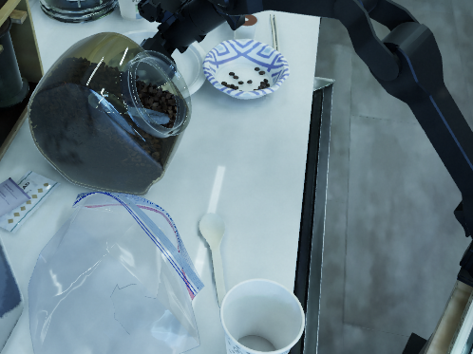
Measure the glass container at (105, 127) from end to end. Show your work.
True span ≈ 21.1 cm
Edges: (39, 80), (178, 148)
Apparent span = √((178 - 39)² + (148 - 80)²) = 155 px
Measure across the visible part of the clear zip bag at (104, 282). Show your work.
True span ≈ 20.8 cm
Edges: (28, 312), (186, 252)
Apparent span = √((186 - 28)² + (312 - 252)²) = 169 px
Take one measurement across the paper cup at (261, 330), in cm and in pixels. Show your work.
True span ≈ 8.4 cm
Edges: (225, 337), (304, 323)
Apparent span = √((304 - 225)² + (337 - 323)²) = 80 px
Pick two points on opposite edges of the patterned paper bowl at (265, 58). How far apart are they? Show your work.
True span ≈ 15.0 cm
Edges: (203, 68), (289, 68)
Apparent span = 289 - 203 = 86 px
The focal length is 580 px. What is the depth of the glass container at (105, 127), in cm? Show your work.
Depth = focal length · true span / apparent span = 580 · 21.1 / 155 = 79.0 cm
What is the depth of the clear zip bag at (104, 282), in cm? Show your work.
Depth = focal length · true span / apparent span = 580 · 20.8 / 169 = 71.4 cm
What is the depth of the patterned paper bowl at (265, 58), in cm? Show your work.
Depth = focal length · true span / apparent span = 580 · 15.0 / 86 = 101.2 cm
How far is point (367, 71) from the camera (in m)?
2.45
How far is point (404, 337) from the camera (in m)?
1.63
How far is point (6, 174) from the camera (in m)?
0.90
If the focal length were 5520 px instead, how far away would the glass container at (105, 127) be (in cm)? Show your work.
Depth = focal length · true span / apparent span = 5520 · 21.1 / 155 = 751.4 cm
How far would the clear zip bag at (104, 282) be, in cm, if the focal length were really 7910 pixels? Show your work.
Depth = focal length · true span / apparent span = 7910 · 20.8 / 169 = 973.5 cm
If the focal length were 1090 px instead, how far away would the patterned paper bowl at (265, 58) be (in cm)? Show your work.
Depth = focal length · true span / apparent span = 1090 · 15.0 / 86 = 190.1 cm
